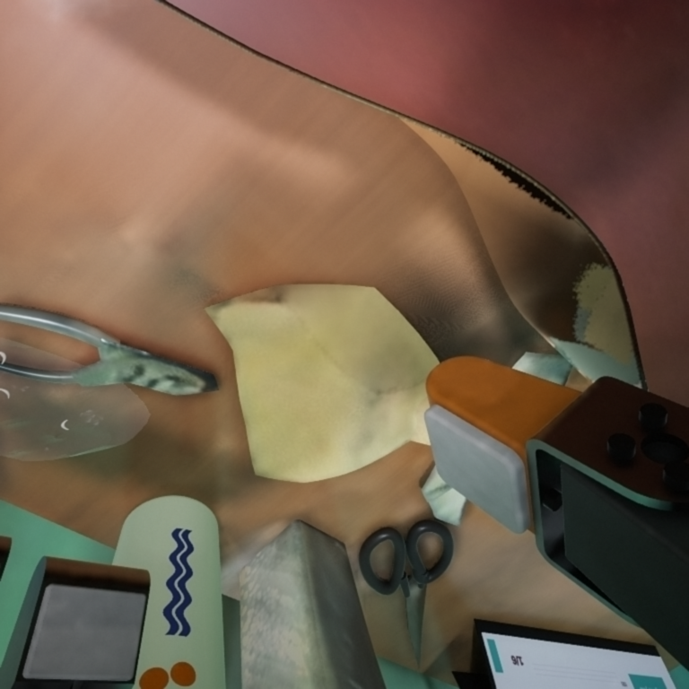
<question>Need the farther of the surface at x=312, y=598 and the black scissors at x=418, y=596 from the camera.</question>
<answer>black scissors at x=418, y=596</answer>
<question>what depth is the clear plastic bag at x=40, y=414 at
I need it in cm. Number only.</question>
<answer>28.8</answer>
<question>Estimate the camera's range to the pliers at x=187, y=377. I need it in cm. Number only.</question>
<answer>29.7</answer>
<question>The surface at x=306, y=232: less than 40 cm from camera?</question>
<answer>yes</answer>
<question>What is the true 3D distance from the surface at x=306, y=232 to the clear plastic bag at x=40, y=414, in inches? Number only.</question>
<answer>6.8</answer>
